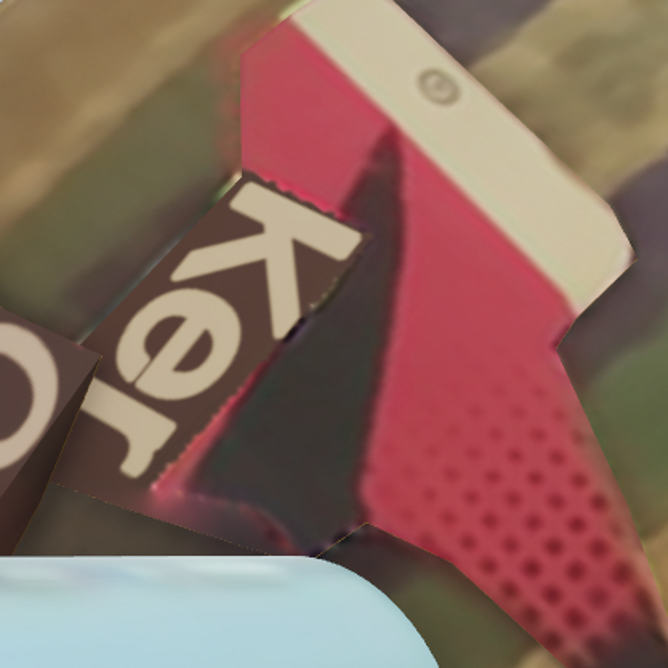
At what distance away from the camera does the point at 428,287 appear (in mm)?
328

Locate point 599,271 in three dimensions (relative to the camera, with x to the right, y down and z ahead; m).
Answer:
(0.075, -0.018, 0.321)

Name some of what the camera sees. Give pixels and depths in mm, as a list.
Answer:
- flat red cardboard (346, 210): 341 mm

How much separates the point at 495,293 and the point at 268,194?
2.99 inches

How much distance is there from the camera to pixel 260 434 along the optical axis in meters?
0.321

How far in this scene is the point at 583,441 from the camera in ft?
0.998

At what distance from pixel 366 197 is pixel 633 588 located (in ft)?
0.440

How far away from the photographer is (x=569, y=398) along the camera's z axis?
309 mm

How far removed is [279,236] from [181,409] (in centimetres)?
5.8

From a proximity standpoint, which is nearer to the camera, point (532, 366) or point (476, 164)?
point (532, 366)

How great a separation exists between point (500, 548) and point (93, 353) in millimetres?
128

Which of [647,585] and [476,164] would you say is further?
[476,164]

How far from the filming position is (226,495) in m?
0.316

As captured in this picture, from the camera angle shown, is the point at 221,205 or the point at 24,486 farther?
the point at 221,205

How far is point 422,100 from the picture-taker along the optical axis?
1.150 feet

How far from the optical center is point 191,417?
1.069 feet

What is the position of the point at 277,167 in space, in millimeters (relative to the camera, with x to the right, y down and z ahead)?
(-17, -51, 350)

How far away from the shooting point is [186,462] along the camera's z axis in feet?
1.054
